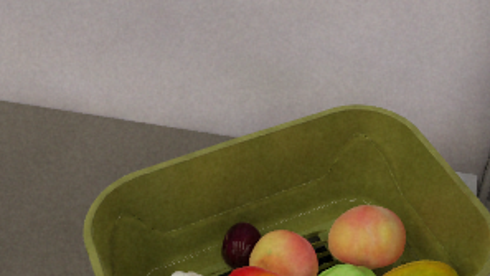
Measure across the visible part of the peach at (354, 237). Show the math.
Real size ≈ 8.9 cm
Edges: (328, 237), (405, 237)
Size in the image = 405 − 328 = 77 px
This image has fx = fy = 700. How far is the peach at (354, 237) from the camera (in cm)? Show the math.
Depth = focal length × real size / size in the image = 700 × 8.9 / 77 = 80.9 cm
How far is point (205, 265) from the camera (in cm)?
84.9
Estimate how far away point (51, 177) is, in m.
0.973
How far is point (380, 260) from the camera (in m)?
0.789
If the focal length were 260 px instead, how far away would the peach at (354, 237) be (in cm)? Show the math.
Depth = focal length × real size / size in the image = 260 × 8.9 / 77 = 30.1 cm
